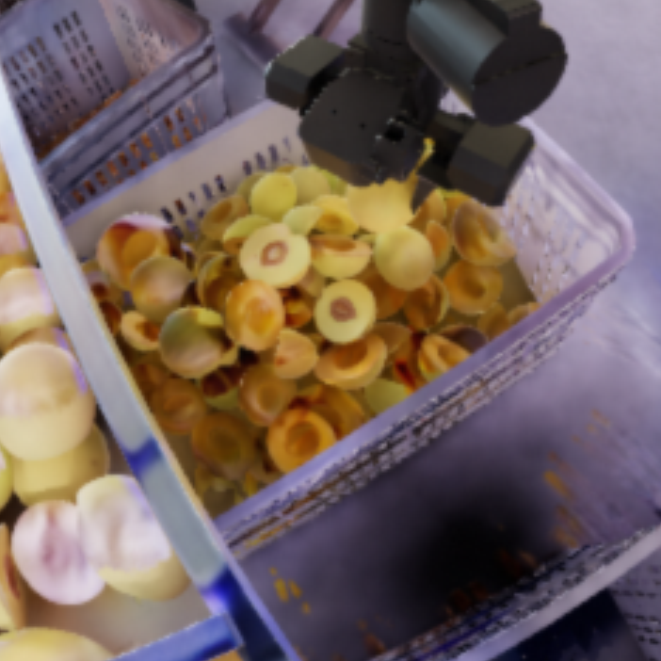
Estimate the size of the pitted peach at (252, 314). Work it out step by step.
True size ≈ 6.2 cm
Edges: (229, 291), (276, 338)
Size in pixels = √((276 − 229)² + (338 − 291)²) = 66 px
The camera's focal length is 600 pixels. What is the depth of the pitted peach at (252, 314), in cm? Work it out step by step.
Depth = focal length × true size ÷ size in pixels = 600 × 6.2 ÷ 66 = 56.4 cm
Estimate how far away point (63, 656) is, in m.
0.238
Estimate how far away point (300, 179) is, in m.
0.649
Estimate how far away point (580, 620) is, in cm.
54.0
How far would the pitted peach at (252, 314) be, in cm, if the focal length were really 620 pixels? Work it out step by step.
Depth = focal length × true size ÷ size in pixels = 620 × 6.2 ÷ 66 = 58.2 cm
